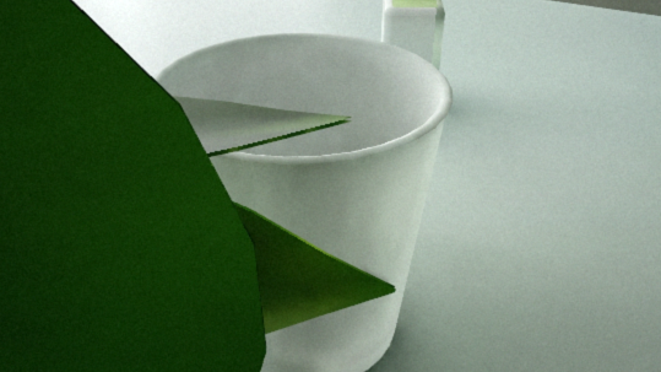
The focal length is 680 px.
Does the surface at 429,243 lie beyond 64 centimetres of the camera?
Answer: No.
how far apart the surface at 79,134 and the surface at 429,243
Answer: 21.5 centimetres.
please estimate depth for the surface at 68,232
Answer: 6.8 centimetres.
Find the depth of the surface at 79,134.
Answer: 6.5 centimetres.
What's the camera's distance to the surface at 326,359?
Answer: 19.6 centimetres.
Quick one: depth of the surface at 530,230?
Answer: 27.7 centimetres.
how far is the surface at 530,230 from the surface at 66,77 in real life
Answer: 23.9 centimetres.
